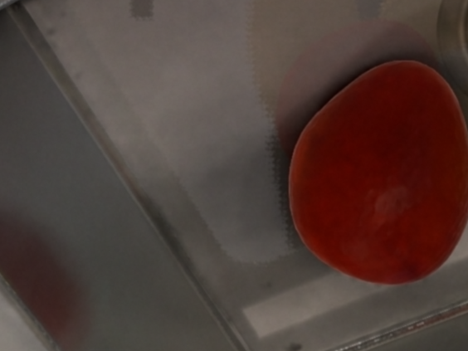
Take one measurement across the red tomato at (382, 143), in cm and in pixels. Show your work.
Physical size ≈ 4.8 cm
Edges: (382, 63), (382, 284)
Size in the image = 284 − 63 = 221 px
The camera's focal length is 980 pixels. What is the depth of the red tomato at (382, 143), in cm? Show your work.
Depth = focal length × physical size ÷ size in the image = 980 × 4.8 ÷ 221 = 21.3 cm
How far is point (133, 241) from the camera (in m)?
0.24
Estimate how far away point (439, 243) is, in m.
0.21
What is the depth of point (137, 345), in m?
0.22
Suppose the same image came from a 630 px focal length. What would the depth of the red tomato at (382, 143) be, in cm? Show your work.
Depth = focal length × physical size ÷ size in the image = 630 × 4.8 ÷ 221 = 13.7 cm
